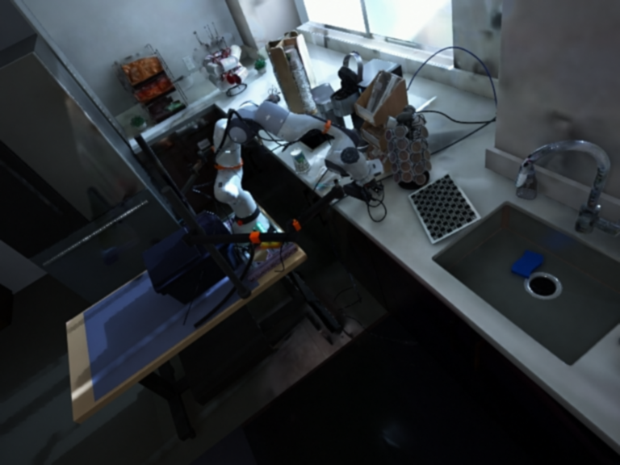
please estimate depth for the wooden cup dispenser at (x=295, y=42)
I'd say 7.0 ft.
please estimate depth for point (x=228, y=162)
I'd say 5.0 ft.
please estimate depth for point (x=185, y=303)
I'd say 5.8 ft.
please estimate depth for the coffee pod carousel at (x=402, y=116)
I'd say 4.8 ft.
please estimate depth for point (x=207, y=411)
I'd say 7.2 ft.
please estimate depth for point (x=186, y=280)
I'd say 5.4 ft.
Quick one: depth of point (x=316, y=54)?
10.0 ft.
